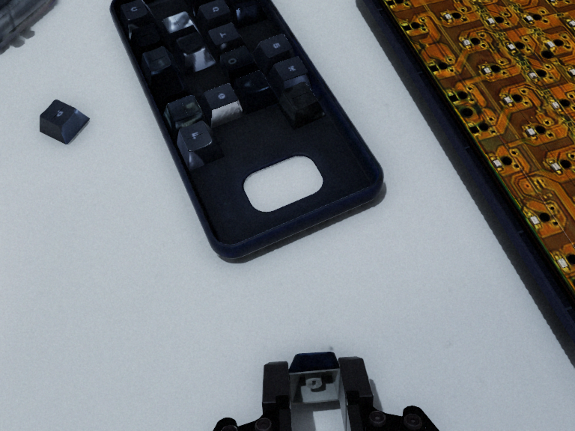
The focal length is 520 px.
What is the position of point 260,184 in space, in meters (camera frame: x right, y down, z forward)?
(-0.013, -0.014, 0.237)

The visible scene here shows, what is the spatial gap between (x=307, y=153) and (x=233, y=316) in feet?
0.274

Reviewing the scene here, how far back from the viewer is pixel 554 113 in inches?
8.93

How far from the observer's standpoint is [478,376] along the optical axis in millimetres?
195

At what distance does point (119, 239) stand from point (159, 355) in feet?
0.182

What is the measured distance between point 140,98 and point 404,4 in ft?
0.466

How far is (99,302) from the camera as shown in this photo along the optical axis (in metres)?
0.213

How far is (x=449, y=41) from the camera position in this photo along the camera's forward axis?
9.75 inches

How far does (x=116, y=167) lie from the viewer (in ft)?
0.801

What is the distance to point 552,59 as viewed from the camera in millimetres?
243

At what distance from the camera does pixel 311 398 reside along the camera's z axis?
17.9 centimetres

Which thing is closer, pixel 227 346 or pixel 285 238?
pixel 227 346

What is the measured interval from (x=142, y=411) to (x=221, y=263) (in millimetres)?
65

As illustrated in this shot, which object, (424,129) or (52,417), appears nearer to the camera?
(52,417)

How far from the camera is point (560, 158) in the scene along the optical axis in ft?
0.706

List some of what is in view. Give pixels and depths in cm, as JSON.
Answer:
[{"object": "black phone case", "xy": [266, 147], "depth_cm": 24.4}, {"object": "loose keycap", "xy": [320, 368], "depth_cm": 16.9}]

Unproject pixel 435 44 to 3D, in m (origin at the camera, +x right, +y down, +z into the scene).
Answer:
(0.071, -0.082, 0.247)

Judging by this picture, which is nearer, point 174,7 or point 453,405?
point 453,405
